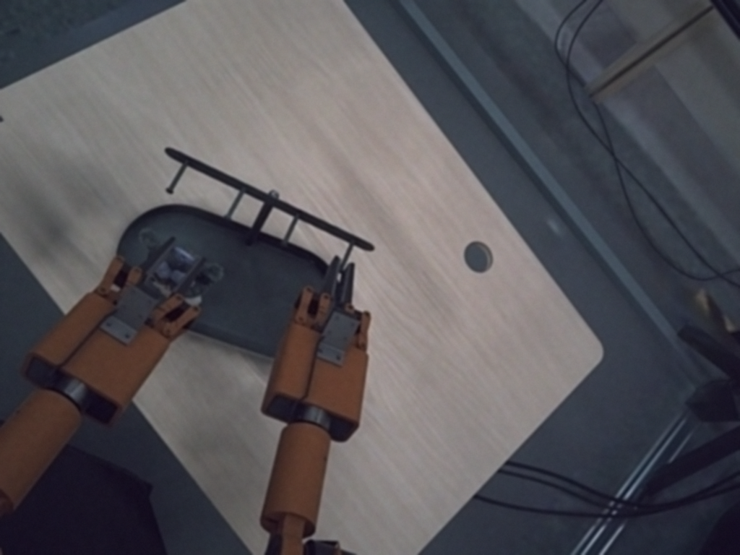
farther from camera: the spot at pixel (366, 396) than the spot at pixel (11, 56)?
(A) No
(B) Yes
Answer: (A)
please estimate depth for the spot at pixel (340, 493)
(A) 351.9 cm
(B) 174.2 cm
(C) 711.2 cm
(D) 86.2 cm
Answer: (D)
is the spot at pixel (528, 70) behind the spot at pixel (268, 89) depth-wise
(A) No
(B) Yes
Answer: (B)
